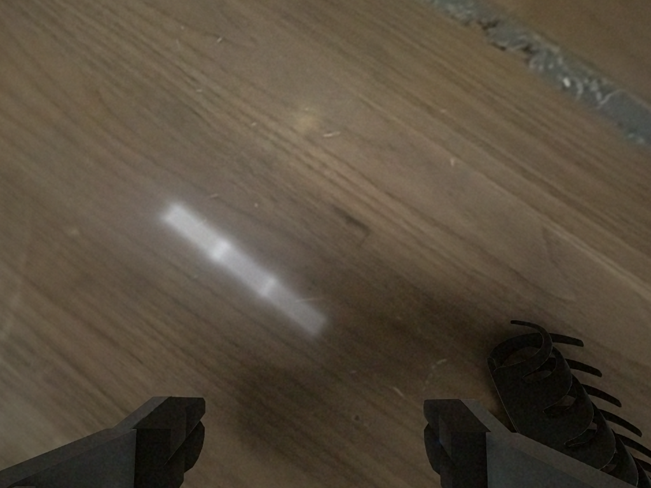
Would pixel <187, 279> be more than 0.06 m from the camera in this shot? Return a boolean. True
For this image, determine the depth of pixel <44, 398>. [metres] 0.124 m
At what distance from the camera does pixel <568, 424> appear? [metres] 0.092 m
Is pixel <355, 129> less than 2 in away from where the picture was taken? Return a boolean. False
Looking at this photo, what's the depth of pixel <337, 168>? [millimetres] 133 mm
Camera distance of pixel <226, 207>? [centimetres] 13.1 cm
